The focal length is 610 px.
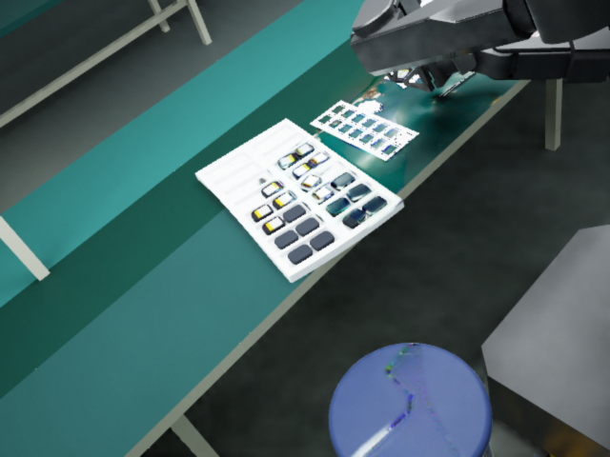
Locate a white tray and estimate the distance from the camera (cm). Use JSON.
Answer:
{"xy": [224, 181], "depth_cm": 151.7}

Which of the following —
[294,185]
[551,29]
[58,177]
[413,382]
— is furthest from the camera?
[58,177]

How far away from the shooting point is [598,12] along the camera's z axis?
0.751 meters

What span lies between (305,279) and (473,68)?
565mm

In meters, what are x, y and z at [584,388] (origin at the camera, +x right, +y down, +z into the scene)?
(0.655, 0.376, 1.418)

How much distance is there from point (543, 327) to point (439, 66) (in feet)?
2.382

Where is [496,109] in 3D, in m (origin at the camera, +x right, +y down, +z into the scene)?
(0.466, -0.290, 1.478)

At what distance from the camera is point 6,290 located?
1.458 meters

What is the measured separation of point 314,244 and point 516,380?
2.090 feet

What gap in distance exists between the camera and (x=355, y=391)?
4.378ft

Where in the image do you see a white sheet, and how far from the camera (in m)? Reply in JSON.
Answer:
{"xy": [404, 138], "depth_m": 1.453}

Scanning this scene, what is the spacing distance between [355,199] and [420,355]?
1.245 feet

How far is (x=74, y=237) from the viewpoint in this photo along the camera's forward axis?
5.028ft

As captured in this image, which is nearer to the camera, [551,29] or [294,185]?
[551,29]

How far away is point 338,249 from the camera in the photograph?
1248mm

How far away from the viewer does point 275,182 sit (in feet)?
4.721

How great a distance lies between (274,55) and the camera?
1913 mm

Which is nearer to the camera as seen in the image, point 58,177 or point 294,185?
point 294,185

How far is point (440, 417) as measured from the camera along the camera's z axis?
1.243 meters
